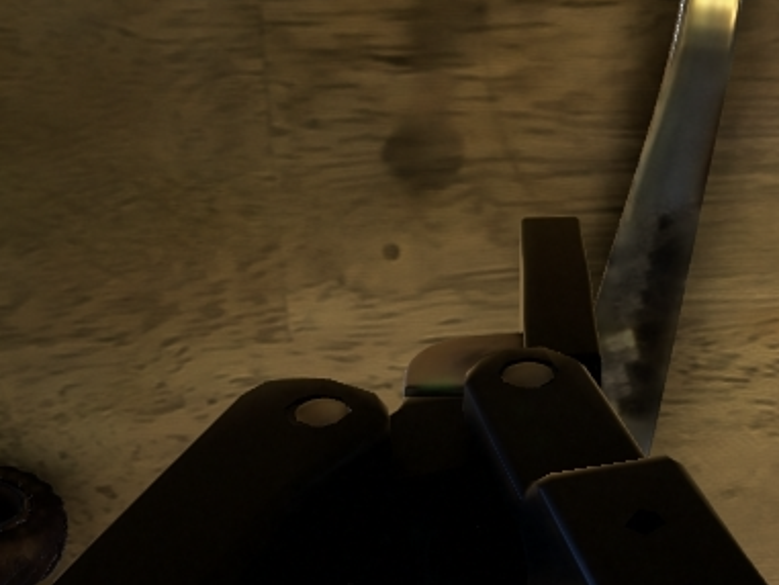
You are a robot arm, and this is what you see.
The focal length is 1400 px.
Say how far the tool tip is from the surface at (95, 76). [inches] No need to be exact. Roughly 5 in.
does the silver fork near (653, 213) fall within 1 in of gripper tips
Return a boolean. False
